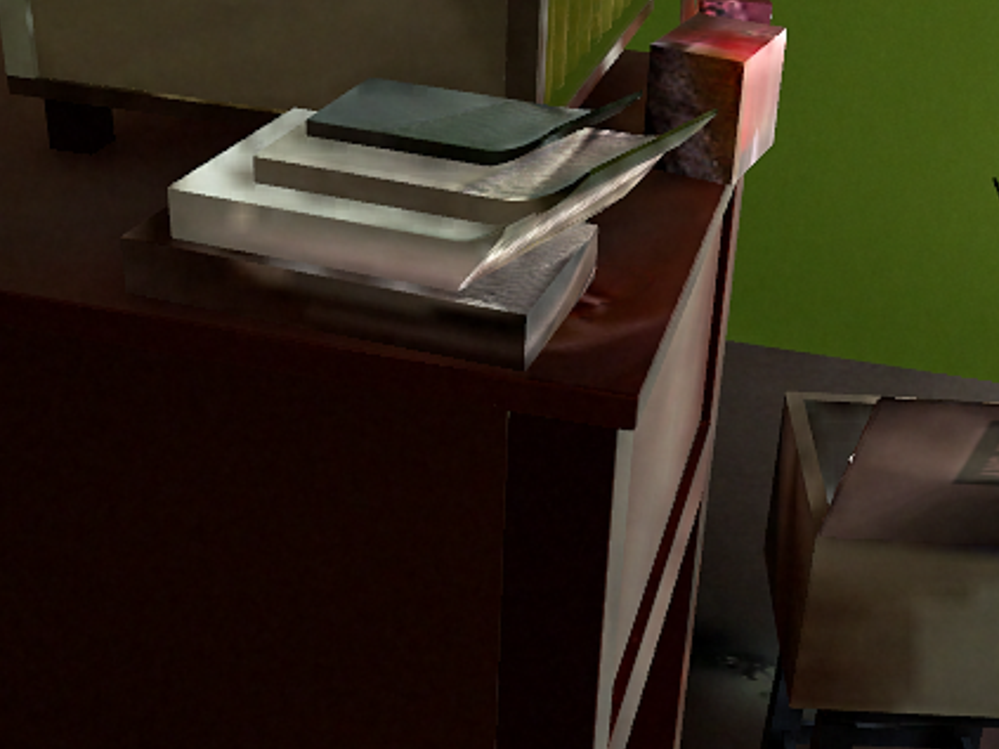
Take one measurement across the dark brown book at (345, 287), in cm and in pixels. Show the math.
True span ≈ 19.7 cm
Endpoints: (125, 279), (578, 297)
Apparent span = √((578 - 125)² + (297 - 279)²) = 453 px
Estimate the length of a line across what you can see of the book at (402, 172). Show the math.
True span ≈ 16.4 cm
Endpoints: (255, 178), (637, 165)
Apparent span = √((637 - 255)² + (178 - 165)²) = 382 px
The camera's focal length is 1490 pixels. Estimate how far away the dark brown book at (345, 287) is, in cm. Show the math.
Distance from the camera = focal length · true span / apparent span = 1490 · 19.7 / 453 = 64.8 cm
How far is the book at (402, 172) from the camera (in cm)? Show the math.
Distance from the camera = focal length · true span / apparent span = 1490 · 16.4 / 382 = 64.0 cm
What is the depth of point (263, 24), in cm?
72.3
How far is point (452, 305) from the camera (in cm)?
60.6
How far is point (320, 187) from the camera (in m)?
0.632
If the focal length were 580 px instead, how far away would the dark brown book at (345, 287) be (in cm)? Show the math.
Distance from the camera = focal length · true span / apparent span = 580 · 19.7 / 453 = 25.2 cm
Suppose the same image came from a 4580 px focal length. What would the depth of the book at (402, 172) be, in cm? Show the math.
Distance from the camera = focal length · true span / apparent span = 4580 · 16.4 / 382 = 196.6 cm
